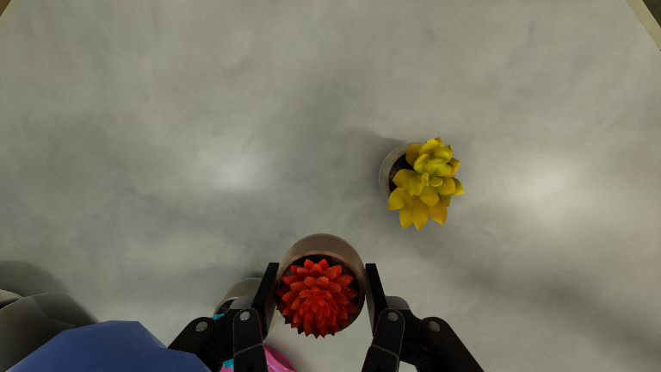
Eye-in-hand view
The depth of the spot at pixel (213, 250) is 251 mm.
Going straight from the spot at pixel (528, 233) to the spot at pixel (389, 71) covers 206 mm.
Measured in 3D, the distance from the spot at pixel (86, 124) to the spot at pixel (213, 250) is 190 mm.
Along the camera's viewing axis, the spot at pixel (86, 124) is 239 mm out.
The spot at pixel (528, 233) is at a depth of 218 mm.
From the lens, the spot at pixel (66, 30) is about 224 mm away.
